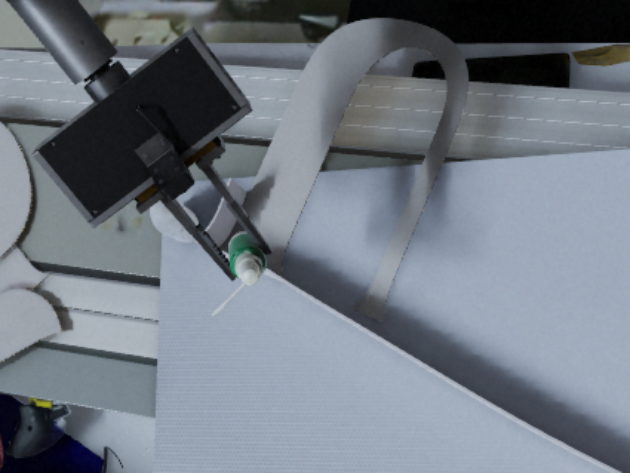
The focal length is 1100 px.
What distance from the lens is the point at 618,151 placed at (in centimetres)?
103.7

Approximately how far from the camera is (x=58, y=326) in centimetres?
112.7

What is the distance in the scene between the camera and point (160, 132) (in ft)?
2.819

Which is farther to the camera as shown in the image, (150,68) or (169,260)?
(169,260)

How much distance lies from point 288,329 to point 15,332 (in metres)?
0.291

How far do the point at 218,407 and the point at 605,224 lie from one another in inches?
16.05

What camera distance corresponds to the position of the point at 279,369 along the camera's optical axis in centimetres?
106.9

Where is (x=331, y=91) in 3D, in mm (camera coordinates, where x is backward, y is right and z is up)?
(-1120, 17, 148)

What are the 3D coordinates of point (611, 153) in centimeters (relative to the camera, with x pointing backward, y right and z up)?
(-103.8, 27.8, 7.8)

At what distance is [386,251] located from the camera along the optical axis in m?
1.068

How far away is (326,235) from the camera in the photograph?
1.089 m

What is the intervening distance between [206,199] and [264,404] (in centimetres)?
22.0

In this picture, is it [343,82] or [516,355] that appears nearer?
[516,355]

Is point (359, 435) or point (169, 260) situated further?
point (169, 260)

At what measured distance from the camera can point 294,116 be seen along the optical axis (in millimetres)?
1124

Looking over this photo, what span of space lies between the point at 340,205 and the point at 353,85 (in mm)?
125

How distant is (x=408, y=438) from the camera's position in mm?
1024

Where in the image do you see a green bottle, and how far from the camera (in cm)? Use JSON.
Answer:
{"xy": [242, 257], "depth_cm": 89.8}
